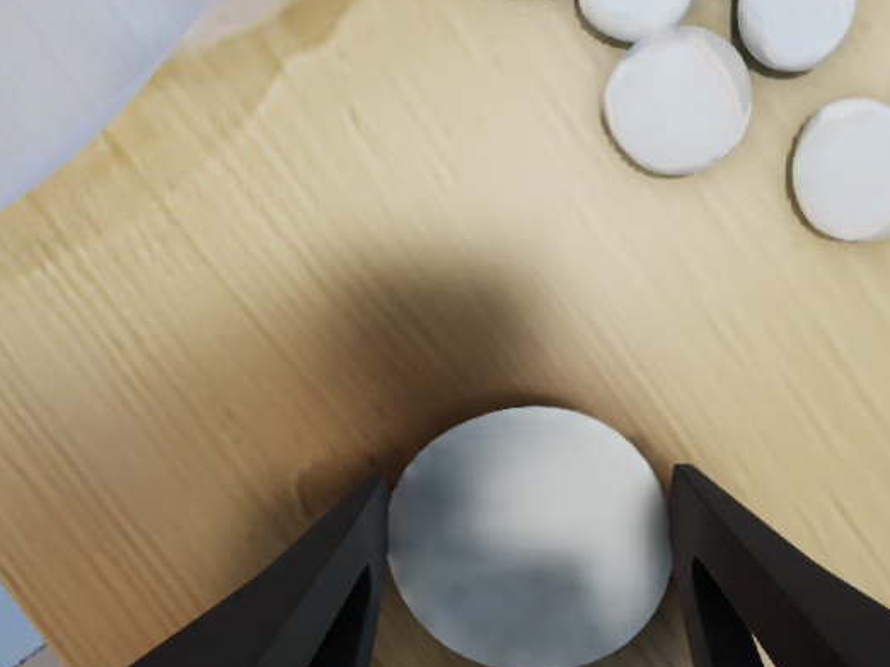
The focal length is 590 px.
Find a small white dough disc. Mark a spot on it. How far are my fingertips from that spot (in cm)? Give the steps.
Where the fingertips would meet: at (527, 496), depth ≈ 10.6 cm
Small white dough disc: at (508, 488), depth ≈ 10.5 cm
Ahead = object depth − fingertip depth = 10.5 − 10.6 = -0.1 cm
Right of the fingertips ≈ -0.3 cm
Down from the fingertips ≈ -0.2 cm
Total distance = √(ahead² + right² + down²) = √((-0.1)² + (-0.3)² + (-0.2)²) = 0.4 cm
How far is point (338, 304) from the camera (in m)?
0.129
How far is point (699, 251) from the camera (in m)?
0.126
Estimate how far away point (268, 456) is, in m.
0.131
